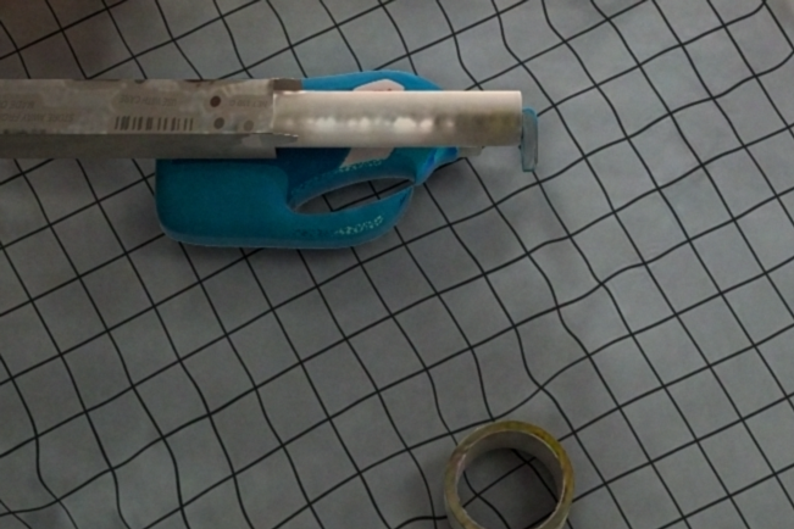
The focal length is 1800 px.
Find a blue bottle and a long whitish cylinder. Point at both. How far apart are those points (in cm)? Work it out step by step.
Blue bottle: pixel (184, 210), depth: about 129.2 cm
Long whitish cylinder: pixel (426, 116), depth: about 127.3 cm
Gap in the image plane: about 18.6 cm
Depth gap = 129.2 - 127.3 = 1.9 cm
Distance = sqrt(gap in the image plane^2 + depth gap^2) = sqrt(18.6^2 + 1.9^2) = 18.7 cm
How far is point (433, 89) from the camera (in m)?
1.333
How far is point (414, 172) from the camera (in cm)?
132.4
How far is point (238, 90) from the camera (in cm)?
127.0
